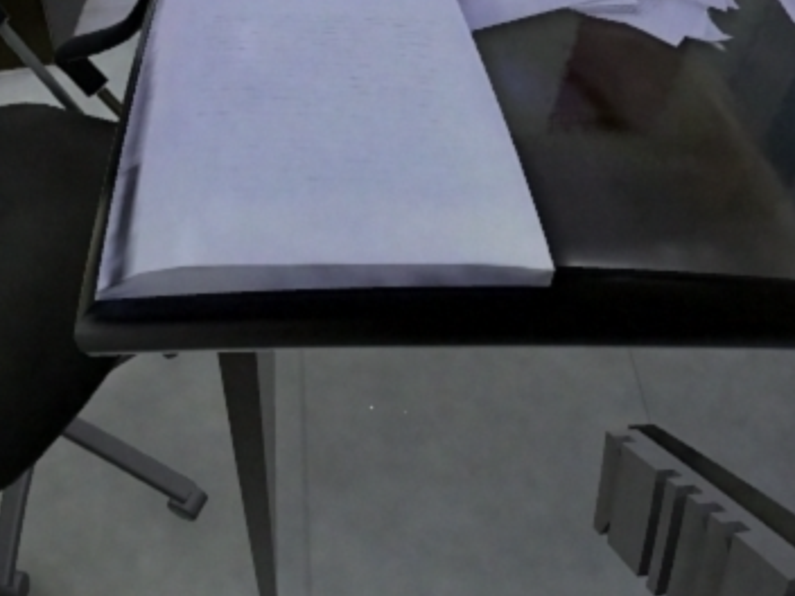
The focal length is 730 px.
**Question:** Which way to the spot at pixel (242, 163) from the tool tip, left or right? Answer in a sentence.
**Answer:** In the photo, the spot at pixel (242, 163) is found to the left of the gripper.

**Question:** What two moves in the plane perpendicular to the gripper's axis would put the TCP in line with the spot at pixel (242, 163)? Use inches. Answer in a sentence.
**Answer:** The alignment correction needed for the spot at pixel (242, 163) in the end effector's frame is 0.4 inches left and 1.8 inches up.

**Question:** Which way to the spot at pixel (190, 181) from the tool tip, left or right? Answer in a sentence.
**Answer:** In the photo, the spot at pixel (190, 181) is found to the left of the gripper.

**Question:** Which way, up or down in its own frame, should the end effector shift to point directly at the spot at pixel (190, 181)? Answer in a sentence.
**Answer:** In the end effector's frame, pointing straight at the spot at pixel (190, 181) requires the gripper to move up.

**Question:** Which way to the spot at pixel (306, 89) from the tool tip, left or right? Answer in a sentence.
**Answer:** In the photo, the spot at pixel (306, 89) is found to the right of the gripper.

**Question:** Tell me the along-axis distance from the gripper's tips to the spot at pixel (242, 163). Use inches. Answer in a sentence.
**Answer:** The forward offset of the spot at pixel (242, 163) from the gripper's fingertips along the gripper's pointing direction is 12.1 inches.

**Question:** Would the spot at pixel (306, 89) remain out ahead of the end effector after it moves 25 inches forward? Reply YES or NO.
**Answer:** NO

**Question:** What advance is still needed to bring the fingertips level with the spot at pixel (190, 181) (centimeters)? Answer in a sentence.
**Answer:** Projected onto the approach axis, the distance from the fingertips to the spot at pixel (190, 181) comes to 29.9 centimeters.

